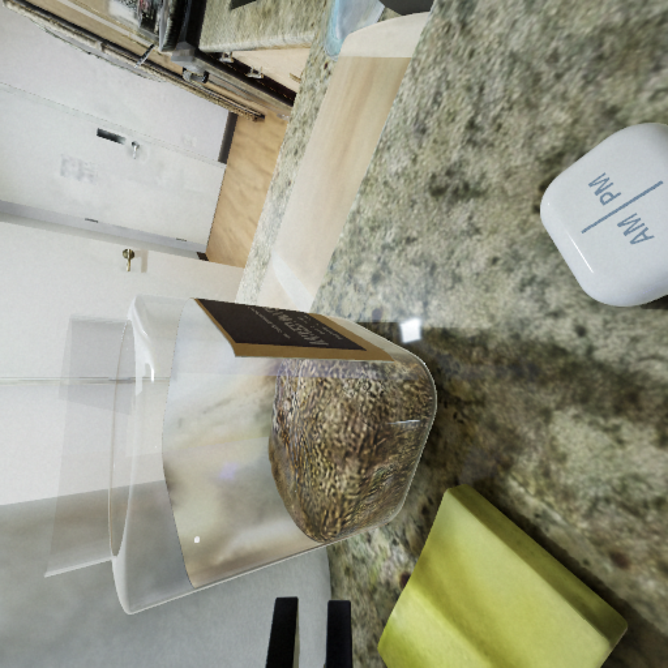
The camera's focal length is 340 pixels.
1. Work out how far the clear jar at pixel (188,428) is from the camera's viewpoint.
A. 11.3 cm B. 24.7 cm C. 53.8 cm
A.
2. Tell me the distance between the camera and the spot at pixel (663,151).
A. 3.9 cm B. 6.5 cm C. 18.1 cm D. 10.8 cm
D.
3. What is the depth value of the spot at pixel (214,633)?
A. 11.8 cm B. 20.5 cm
B.
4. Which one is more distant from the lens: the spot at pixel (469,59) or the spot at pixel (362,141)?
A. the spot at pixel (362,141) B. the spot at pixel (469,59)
A.
